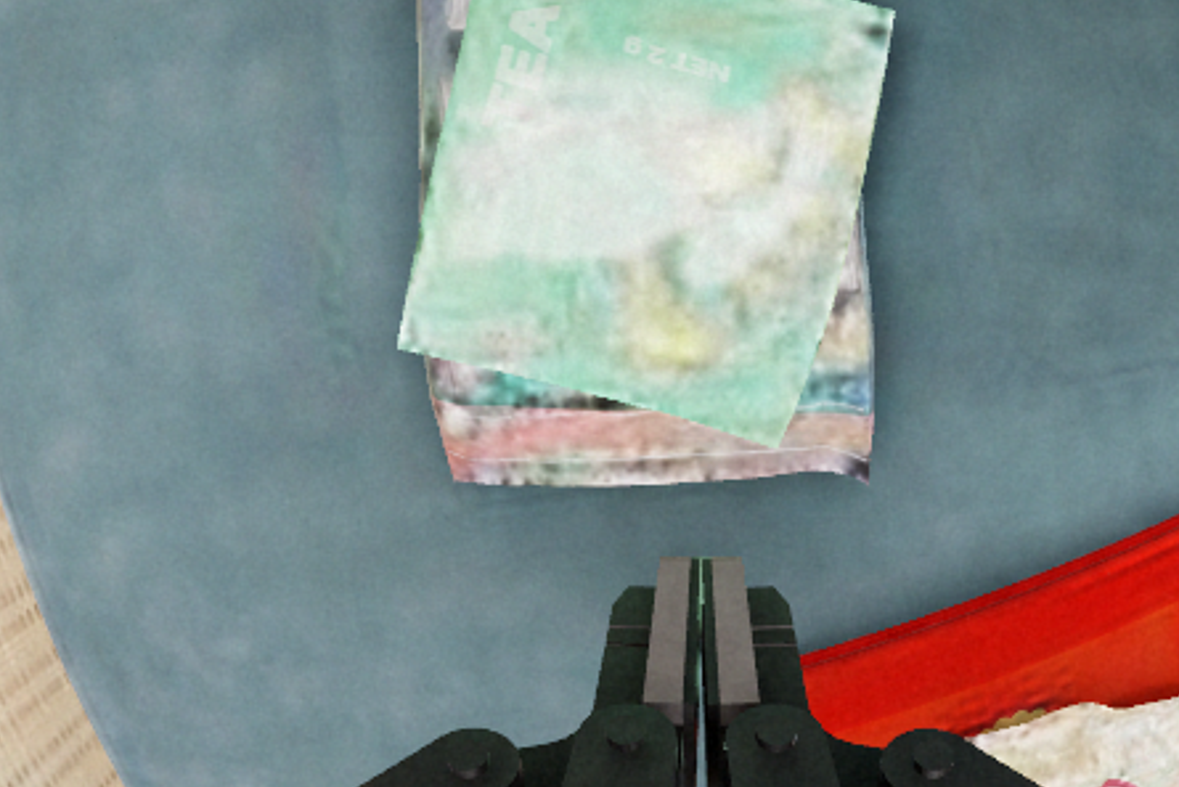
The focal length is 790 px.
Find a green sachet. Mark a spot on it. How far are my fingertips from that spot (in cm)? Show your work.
Where the fingertips would meet: pixel (701, 624), depth ≈ 12.4 cm
Green sachet: pixel (613, 75), depth ≈ 15.6 cm
Ahead = object depth − fingertip depth = 15.6 − 12.4 = 3.2 cm
Right of the fingertips ≈ -1.8 cm
Down from the fingertips ≈ -10.1 cm
Straight-line distance = √(ahead² + right² + down²) = √(3.2² + (-1.8)² + (-10.1)²) = 10.7 cm
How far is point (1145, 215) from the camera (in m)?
0.18
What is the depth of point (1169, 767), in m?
0.18
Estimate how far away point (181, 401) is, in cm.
18.7
